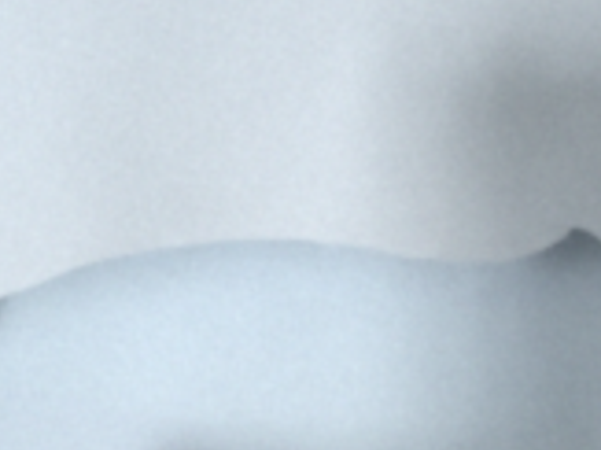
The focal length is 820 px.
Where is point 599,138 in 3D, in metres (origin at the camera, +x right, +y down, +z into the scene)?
(0.038, -0.011, 0.101)

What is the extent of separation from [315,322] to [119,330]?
2.9 cm

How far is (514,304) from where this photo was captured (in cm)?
12.2

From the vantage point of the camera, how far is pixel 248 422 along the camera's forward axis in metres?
0.135

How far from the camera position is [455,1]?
9.3 centimetres

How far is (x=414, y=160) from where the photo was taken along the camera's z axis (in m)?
0.104

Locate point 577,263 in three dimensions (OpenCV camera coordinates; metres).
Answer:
(0.041, 0.006, 0.119)

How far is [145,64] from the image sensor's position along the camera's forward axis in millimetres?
98

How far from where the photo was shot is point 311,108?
0.100 m

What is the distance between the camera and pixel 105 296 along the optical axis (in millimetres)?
124

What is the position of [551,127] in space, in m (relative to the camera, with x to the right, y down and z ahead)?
(0.032, -0.012, 0.101)

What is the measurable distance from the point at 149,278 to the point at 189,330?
1.1 centimetres

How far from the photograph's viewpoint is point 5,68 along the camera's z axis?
99 millimetres

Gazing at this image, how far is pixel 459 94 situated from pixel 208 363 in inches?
2.32

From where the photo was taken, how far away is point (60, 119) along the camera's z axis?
102 millimetres
